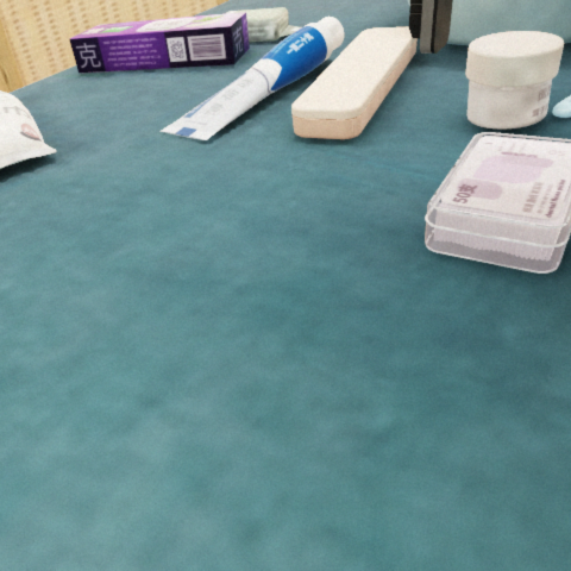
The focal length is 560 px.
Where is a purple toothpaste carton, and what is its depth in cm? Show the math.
Location: (177, 39)
Endpoints: (72, 52), (248, 37)
Size in the image = √((248 - 72)² + (52 - 37)²) = 177 px
Real size ≈ 19.6 cm
Depth = focal length · real size / size in the image = 560 · 19.6 / 177 = 62.0 cm
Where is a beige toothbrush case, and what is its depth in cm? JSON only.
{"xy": [340, 131], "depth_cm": 38.7}
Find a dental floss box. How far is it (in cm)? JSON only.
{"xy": [533, 209], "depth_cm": 24.6}
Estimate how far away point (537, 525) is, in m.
0.164
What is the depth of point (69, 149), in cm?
45.8
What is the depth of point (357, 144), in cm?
38.4
